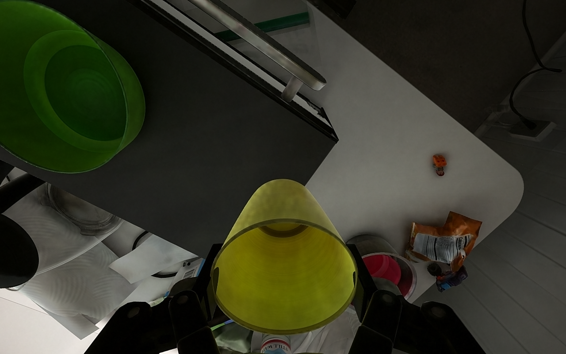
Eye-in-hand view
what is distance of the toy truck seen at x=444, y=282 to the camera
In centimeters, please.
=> Depth: 49.8 cm.
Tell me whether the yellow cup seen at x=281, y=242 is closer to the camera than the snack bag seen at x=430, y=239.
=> Yes.
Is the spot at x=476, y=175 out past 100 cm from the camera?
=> No.
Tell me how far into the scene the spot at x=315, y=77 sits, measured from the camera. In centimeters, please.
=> 20.1 cm from the camera.
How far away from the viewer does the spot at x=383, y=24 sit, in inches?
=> About 39.7 in.
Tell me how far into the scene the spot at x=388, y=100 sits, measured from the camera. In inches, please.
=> 16.1 in, roughly.
